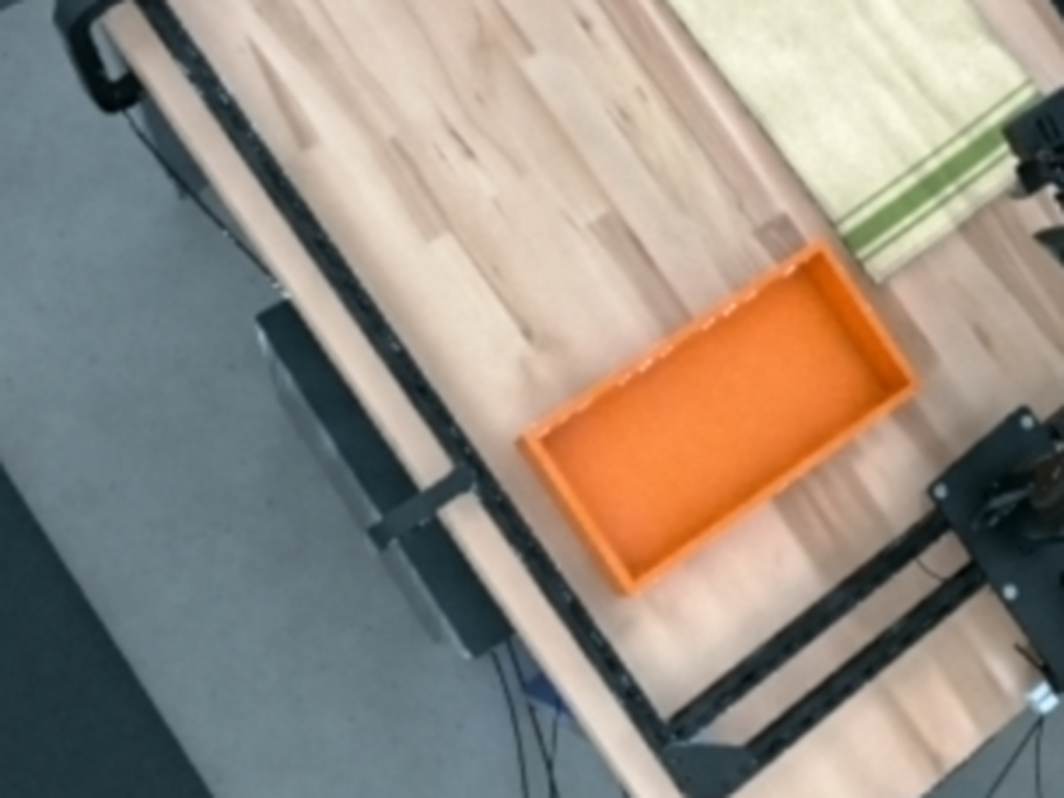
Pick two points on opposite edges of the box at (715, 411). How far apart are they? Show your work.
Real span ≈ 15.2 cm
Edge pixels: (668, 340), (772, 496)
Span in the image = sqrt((772 - 668)^2 + (496 - 340)^2) = 187 px
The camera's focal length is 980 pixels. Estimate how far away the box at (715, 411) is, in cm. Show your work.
Distance = focal length * real span / span in the image = 980 * 15.2 / 187 = 79.7 cm
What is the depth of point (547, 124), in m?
0.840
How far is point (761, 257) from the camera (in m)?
0.859
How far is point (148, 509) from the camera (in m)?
1.543
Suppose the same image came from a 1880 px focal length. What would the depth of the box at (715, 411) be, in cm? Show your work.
Distance = focal length * real span / span in the image = 1880 * 15.2 / 187 = 152.8 cm
